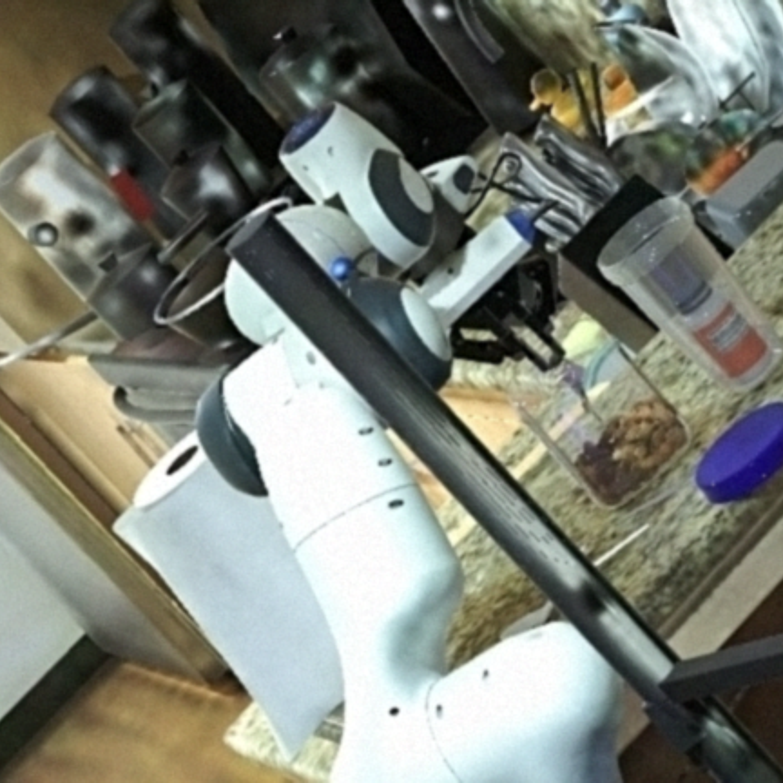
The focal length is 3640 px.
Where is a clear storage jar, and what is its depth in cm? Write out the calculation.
Location: (635, 432)
Opposite edges: (542, 443), (635, 362)
Size in the image = √((635 - 542)² + (443 - 362)²) = 123 px
Actual size ≈ 11.8 cm
Depth = focal length · actual size / size in the image = 3640 · 11.8 / 123 = 349.2 cm
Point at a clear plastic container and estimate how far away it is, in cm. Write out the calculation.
Location: (669, 278)
Opposite edges: (628, 223), (774, 369)
Size in the image = √((774 - 628)² + (369 - 223)²) = 206 px
Actual size ≈ 19.9 cm
Depth = focal length · actual size / size in the image = 3640 · 19.9 / 206 = 351.6 cm
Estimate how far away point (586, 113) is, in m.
4.117
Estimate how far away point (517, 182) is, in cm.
399.2
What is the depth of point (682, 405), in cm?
358.3
